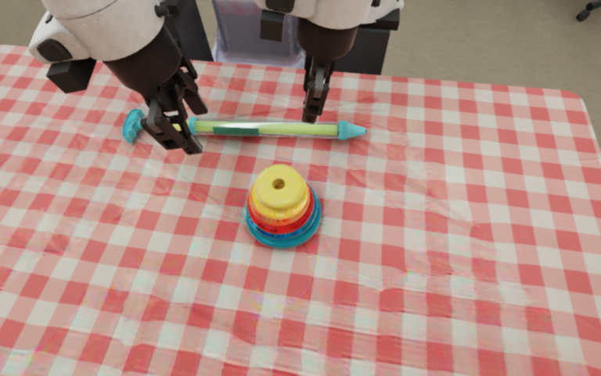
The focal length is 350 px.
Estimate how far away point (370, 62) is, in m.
0.828
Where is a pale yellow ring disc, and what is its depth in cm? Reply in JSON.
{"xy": [269, 181], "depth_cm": 47.2}
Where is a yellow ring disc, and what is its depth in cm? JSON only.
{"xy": [304, 197], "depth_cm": 47.6}
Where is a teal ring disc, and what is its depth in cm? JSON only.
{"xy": [279, 246], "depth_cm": 50.5}
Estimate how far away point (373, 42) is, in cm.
78.1
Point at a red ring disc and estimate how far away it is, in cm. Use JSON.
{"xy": [298, 222], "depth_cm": 48.9}
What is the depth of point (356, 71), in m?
0.859
